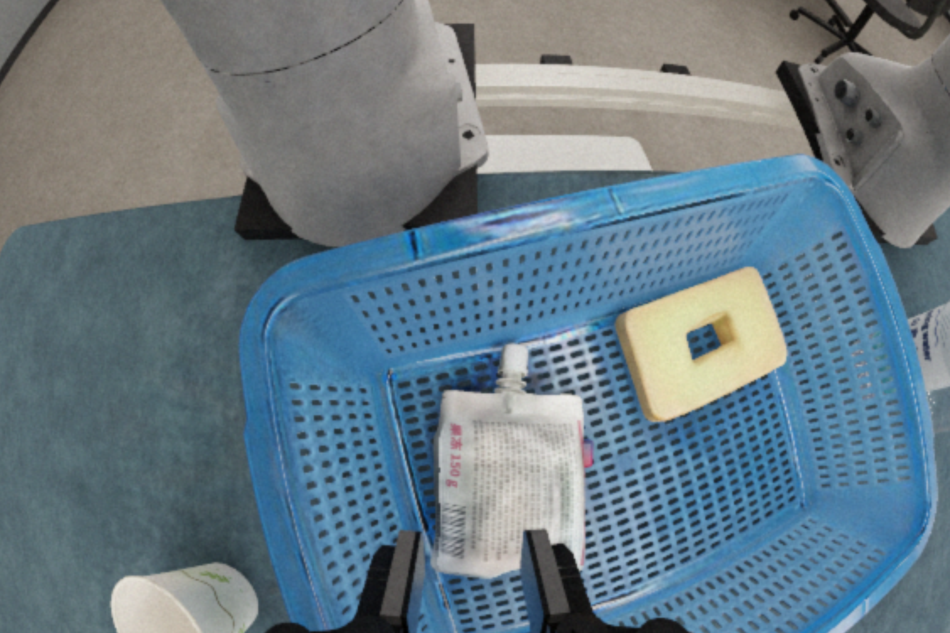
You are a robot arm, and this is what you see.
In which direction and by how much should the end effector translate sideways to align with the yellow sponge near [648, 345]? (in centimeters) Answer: right 10.4
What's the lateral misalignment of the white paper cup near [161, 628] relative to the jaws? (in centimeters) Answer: left 18.7
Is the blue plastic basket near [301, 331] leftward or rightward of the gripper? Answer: left
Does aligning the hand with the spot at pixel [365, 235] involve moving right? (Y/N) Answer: N
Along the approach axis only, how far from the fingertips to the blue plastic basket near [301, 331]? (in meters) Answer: 0.077
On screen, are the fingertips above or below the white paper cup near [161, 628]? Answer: above
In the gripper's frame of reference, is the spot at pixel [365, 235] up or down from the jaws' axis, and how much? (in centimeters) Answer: up 9.2
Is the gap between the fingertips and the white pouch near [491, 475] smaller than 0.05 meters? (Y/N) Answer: N
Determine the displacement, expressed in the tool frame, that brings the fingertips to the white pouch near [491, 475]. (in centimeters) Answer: right 1.2 / down 2.9 / forward 9.4
